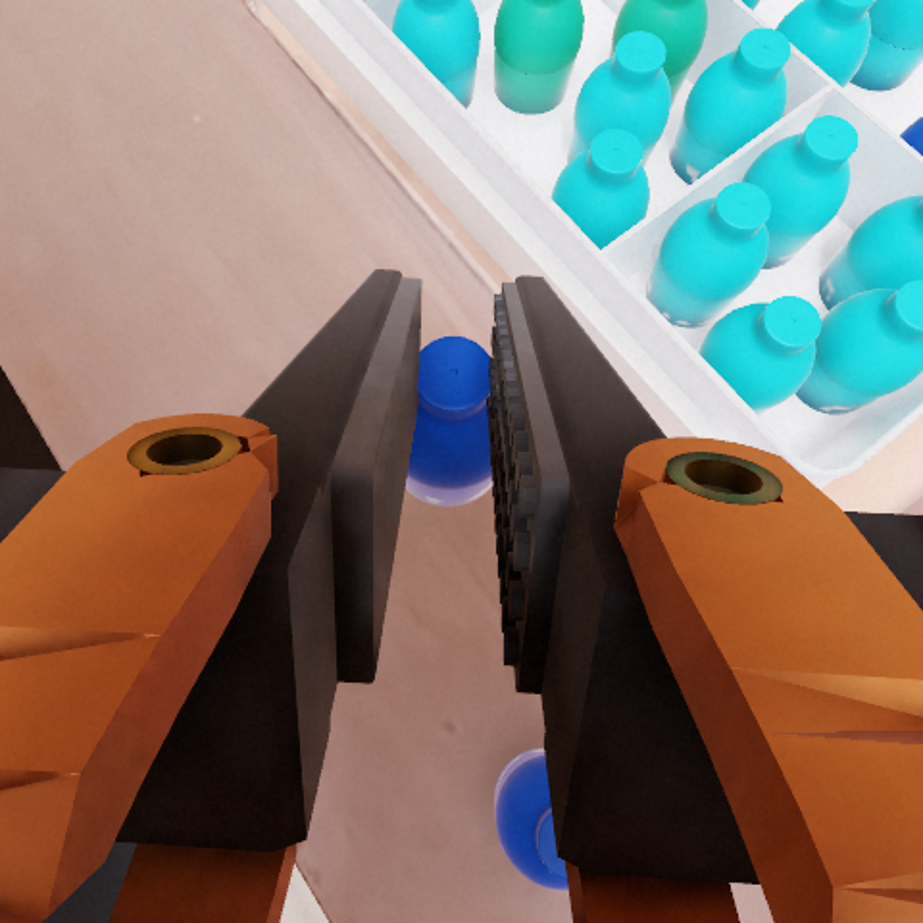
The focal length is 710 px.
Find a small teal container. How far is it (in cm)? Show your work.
Position in the image: (685, 295)
Edges: (677, 219), (747, 286)
Size in pixels = sqrt((747 - 677)^2 + (286 - 219)^2) = 97 px
Real size: about 2.4 cm
Depth = focal length * real size / size in pixels = 710 * 2.4 / 97 = 17.6 cm
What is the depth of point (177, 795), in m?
0.04
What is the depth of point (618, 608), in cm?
3.7
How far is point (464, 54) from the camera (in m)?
0.20
